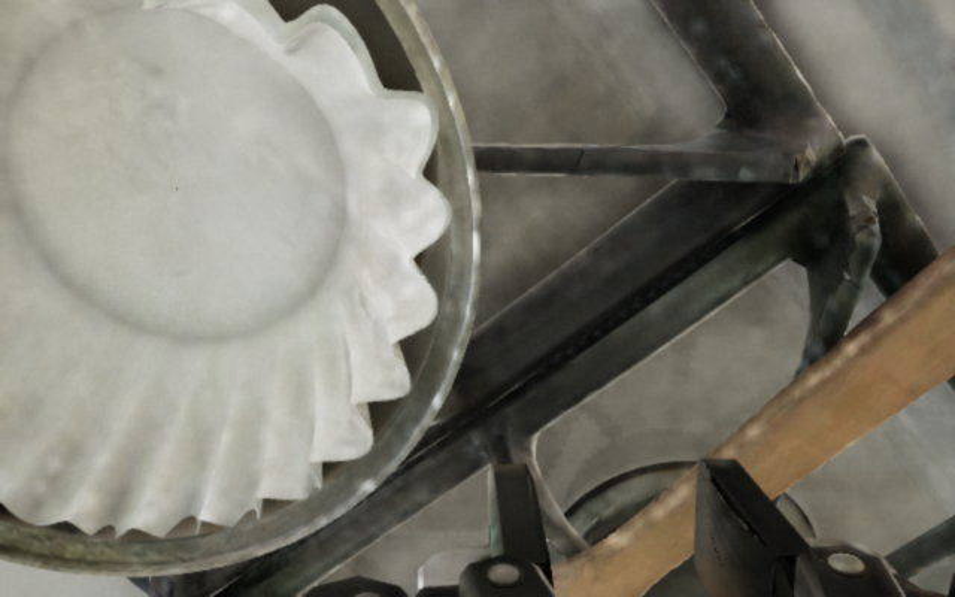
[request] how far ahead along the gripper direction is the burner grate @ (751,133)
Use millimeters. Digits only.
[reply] 82
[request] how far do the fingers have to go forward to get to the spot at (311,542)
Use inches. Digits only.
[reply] 4.9
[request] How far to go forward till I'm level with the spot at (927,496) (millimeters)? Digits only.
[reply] 146
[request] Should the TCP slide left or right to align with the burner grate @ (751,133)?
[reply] right
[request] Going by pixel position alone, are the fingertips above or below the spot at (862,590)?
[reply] above
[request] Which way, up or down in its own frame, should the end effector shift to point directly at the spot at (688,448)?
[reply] down
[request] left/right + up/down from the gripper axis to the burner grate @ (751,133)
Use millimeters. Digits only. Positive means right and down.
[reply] (49, -66)
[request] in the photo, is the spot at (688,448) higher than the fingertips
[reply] yes
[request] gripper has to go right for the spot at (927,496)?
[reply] yes
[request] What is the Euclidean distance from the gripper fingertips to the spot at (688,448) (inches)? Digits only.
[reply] 6.5
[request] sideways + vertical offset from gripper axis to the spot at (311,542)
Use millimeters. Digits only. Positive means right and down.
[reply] (-75, 67)
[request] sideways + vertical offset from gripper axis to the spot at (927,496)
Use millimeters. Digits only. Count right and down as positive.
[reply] (143, 65)
